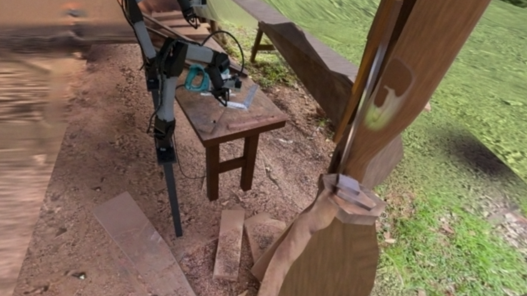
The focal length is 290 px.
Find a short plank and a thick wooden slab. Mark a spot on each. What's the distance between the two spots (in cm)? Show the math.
Short plank: at (232, 231), depth ≈ 194.0 cm
Thick wooden slab: at (309, 278), depth ≈ 135.1 cm
Offset in the image plane ≈ 39.7 cm
Depth offset = 194.0 − 135.1 = 58.9 cm
Distance = √(offset in the image plane² + depth offset²) = √(39.7² + 58.9²) = 71.0 cm
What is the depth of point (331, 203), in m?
1.13
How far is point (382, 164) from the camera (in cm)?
137.2
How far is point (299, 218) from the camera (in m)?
1.24
